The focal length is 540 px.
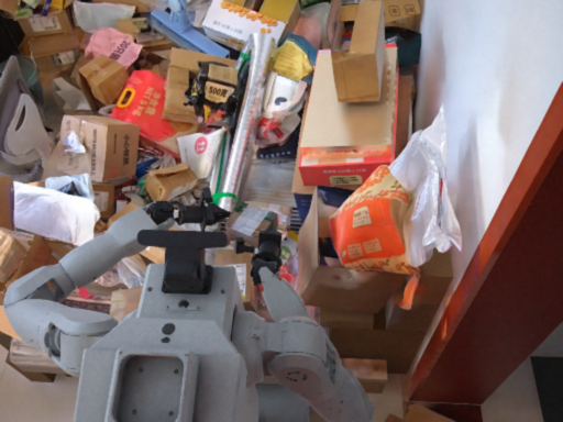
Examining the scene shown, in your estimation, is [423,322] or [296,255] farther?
[296,255]

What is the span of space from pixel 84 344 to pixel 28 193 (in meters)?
0.893

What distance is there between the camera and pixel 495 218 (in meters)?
1.126

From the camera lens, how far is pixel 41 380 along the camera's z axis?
2.126 meters

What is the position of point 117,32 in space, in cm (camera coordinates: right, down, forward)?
(-74.3, -80.8, 242.3)

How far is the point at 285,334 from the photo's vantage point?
3.546ft

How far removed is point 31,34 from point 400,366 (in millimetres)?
2310

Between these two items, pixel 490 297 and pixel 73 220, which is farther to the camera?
pixel 73 220

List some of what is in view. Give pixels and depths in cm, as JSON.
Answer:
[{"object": "open brown carton", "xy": [320, 287], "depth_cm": 158.4}, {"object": "white carton", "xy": [227, 40], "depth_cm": 228.0}, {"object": "large white mailer", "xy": [429, 212], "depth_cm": 128.0}, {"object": "black snack pack", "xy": [222, 88], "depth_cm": 196.1}, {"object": "large brown carton", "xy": [99, 136], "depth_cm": 189.9}, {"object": "open brown box", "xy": [365, 18], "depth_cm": 165.6}]

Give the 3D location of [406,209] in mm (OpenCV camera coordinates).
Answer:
(336, -4, 1440)

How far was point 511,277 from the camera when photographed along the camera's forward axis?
4.012 ft

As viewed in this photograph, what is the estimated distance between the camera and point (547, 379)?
6.803ft

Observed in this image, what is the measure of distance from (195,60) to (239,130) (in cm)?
33.7

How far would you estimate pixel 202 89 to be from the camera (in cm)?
193.8

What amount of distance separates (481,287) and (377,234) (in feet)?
0.958

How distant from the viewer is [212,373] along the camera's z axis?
889 millimetres

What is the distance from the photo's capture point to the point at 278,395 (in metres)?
1.846

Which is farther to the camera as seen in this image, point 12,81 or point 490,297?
point 12,81
